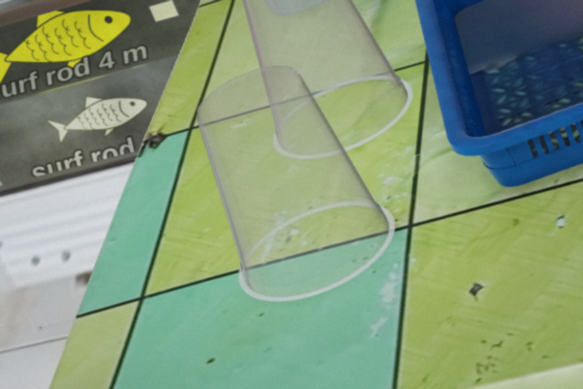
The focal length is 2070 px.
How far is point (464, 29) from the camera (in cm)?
154.6
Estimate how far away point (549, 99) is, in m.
1.406
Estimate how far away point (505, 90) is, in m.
1.439
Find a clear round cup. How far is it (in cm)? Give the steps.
Pixel: (297, 221)
Edges: (268, 67), (327, 291)
Apparent span = sqrt((327 - 268)^2 + (291 - 67)^2) = 232 px
Real span ≈ 14.5 cm
Distance from the camera = focal length * real span / apparent span = 2070 * 14.5 / 232 = 129.4 cm
